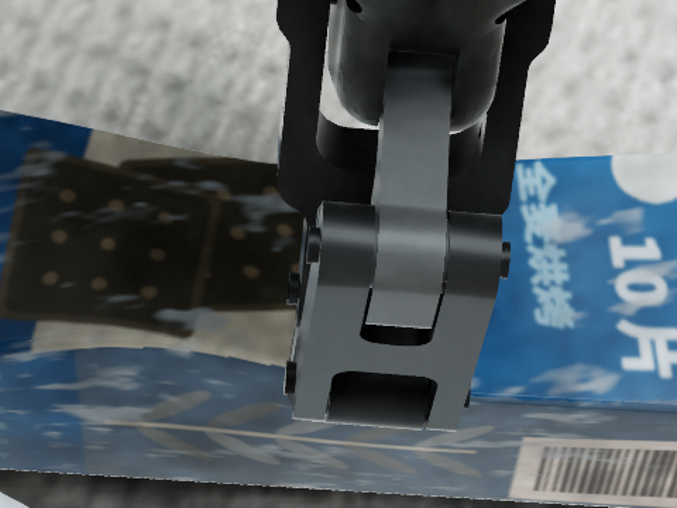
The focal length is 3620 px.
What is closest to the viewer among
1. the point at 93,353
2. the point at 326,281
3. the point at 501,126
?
the point at 326,281

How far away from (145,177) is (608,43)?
119 mm

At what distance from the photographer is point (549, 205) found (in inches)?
24.39

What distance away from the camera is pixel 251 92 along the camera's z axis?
684 millimetres

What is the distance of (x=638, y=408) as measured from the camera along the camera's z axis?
0.609 metres

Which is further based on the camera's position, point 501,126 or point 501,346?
point 501,346

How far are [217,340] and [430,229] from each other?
129 mm

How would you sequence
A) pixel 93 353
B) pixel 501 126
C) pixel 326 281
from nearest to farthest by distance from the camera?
pixel 326 281 → pixel 501 126 → pixel 93 353

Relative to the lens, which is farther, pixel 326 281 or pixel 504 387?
pixel 504 387

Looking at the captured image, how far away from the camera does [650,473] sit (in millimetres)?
631

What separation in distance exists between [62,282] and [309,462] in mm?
57

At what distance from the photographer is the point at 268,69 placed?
68.6cm

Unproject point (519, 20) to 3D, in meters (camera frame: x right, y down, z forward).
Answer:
(0.026, -0.033, 0.510)

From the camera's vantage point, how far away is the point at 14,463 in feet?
2.086

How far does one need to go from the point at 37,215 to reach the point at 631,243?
101 mm

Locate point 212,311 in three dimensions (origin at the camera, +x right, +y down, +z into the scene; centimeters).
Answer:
(-2.1, 1.0, 60.6)

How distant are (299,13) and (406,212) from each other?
4.2 cm

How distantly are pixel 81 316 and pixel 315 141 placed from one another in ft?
0.316

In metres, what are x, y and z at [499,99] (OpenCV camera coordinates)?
(0.023, -0.022, 0.517)

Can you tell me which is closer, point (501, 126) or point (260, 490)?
point (501, 126)

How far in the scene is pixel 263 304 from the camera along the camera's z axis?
0.608m

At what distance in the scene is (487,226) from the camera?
1.580 ft

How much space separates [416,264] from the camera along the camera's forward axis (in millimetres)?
480
